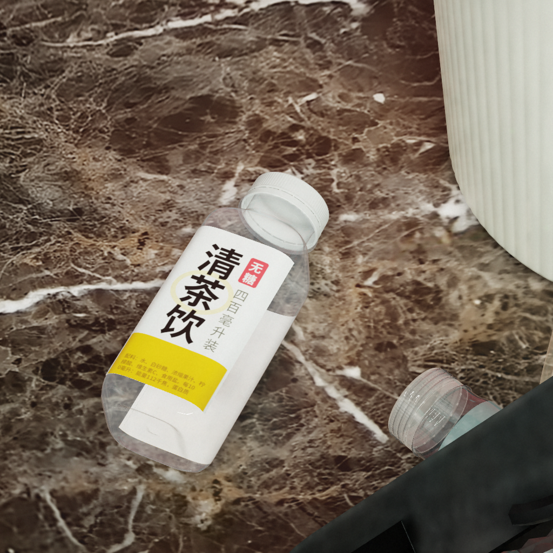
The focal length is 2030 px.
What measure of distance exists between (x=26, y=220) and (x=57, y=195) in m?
0.02

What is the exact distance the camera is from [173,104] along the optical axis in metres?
1.07

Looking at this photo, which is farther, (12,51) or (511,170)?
(12,51)

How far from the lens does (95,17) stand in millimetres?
1110

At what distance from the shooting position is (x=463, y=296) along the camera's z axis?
98.2 centimetres

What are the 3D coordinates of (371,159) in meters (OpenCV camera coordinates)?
(0.049, -0.060, 1.037)

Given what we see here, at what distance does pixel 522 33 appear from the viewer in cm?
84.1

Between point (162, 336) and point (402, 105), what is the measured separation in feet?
0.72

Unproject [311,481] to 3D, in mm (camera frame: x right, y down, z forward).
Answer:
(16, 94, 926)

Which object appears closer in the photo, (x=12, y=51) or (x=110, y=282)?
(x=110, y=282)

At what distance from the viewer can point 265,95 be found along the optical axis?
1068mm

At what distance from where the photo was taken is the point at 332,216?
3.336 ft

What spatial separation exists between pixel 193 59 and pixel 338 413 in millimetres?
239

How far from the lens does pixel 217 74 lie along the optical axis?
1079mm

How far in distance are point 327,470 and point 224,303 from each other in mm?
90

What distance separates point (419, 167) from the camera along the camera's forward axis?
1.03 meters
